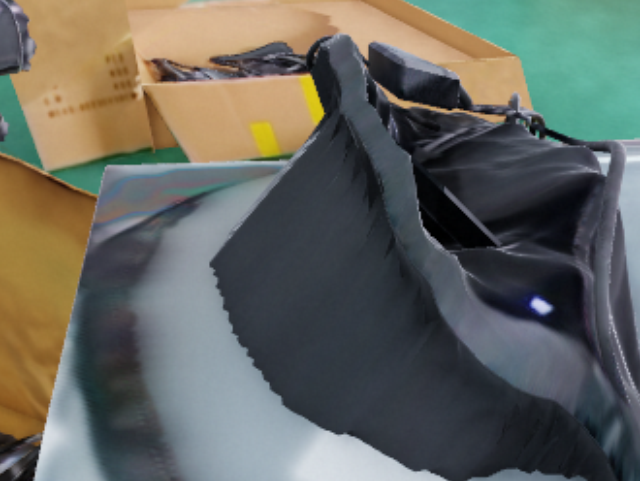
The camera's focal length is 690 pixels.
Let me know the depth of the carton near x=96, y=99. 172.4 centimeters
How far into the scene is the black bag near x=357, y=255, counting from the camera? 29.2 centimeters
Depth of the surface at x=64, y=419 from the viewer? 29.5 centimeters
